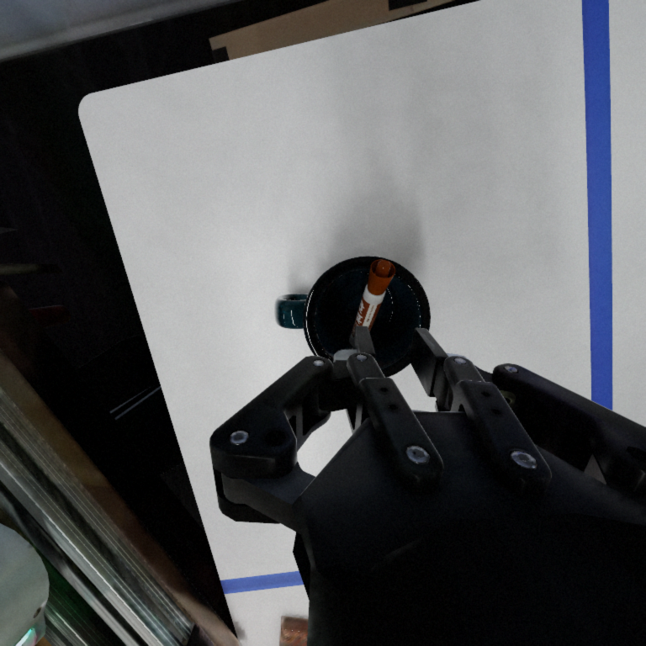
Out of the point at 145,452 and the point at 524,251, which is closer in?
Options: the point at 145,452 | the point at 524,251
the point at 524,251
how far away is the point at 568,178 from the camera in this shot
Options: 16 cm | 9 cm | 30 cm
30 cm
If you stretched a string from the point at 536,183 straight to the point at 524,251, how long would it be?
Options: 27 cm | 7 cm | 13 cm | 3 cm
7 cm
